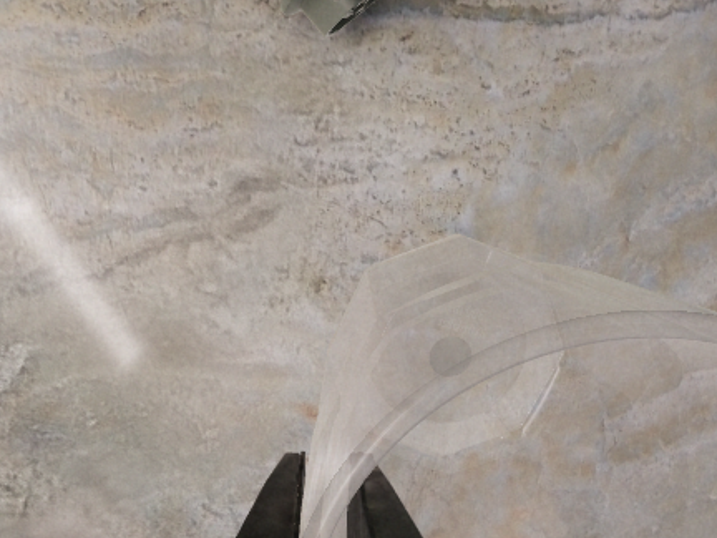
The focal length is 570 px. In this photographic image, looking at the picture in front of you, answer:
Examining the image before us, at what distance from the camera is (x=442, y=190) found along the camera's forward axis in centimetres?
20.4

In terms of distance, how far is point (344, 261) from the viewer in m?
0.207

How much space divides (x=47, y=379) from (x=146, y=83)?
11.3 centimetres

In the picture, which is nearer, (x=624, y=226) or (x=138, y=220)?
(x=138, y=220)

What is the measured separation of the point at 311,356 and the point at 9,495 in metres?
0.129

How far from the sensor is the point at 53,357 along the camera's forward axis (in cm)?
20.4

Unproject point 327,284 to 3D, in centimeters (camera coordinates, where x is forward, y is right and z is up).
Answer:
(20.9, -1.1, -0.6)

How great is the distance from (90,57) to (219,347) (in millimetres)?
108

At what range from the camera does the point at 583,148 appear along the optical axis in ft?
0.676

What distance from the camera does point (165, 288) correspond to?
20.2cm

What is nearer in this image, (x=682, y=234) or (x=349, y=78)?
(x=349, y=78)

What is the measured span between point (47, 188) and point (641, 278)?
0.217 meters

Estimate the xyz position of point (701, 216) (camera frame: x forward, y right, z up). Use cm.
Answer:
(21.8, 12.7, 1.9)

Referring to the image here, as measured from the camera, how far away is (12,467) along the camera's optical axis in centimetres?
21.4

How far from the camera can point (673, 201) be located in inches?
8.46

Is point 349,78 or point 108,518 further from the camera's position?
point 108,518

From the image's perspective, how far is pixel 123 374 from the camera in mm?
209

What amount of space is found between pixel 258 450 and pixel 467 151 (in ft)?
0.452

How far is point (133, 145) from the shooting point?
0.620ft

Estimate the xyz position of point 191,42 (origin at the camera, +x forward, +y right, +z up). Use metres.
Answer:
(0.183, -0.054, 0.073)

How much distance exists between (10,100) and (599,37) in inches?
7.74
